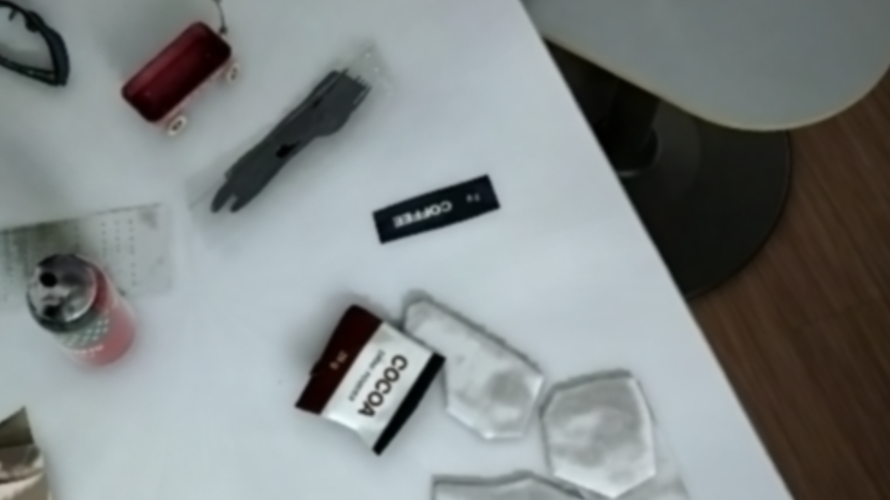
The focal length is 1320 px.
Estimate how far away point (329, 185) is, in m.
1.157
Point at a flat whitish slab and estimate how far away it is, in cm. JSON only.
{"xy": [596, 450], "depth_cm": 104.9}
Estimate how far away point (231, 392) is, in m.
1.105
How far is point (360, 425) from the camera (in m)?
1.056
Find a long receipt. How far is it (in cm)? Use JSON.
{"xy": [143, 253], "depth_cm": 115.3}
